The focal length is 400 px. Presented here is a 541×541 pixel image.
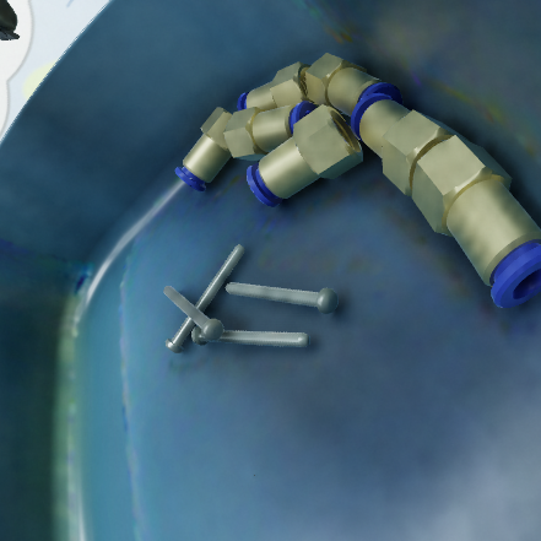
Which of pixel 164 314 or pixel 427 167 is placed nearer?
pixel 427 167

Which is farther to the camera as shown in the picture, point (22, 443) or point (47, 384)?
point (47, 384)

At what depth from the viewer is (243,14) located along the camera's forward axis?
0.11 m

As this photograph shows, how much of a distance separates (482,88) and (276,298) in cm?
5.9

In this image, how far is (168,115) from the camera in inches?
5.25

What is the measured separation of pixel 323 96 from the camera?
0.10 metres

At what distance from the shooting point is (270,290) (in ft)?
0.29

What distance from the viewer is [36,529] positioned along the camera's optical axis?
87 mm

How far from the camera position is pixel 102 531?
9.1 centimetres

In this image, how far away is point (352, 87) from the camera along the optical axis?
89 mm

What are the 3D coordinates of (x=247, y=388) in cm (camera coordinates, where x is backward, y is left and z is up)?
(-8.4, 0.5, -2.5)

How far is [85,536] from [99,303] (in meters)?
0.09

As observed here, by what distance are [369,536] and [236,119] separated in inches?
4.29

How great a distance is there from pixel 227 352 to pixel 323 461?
1.45 inches

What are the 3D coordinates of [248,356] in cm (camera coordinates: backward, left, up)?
(-8.8, 0.5, -1.9)

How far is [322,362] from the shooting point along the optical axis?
7.5cm

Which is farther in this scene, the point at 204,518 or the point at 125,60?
the point at 125,60
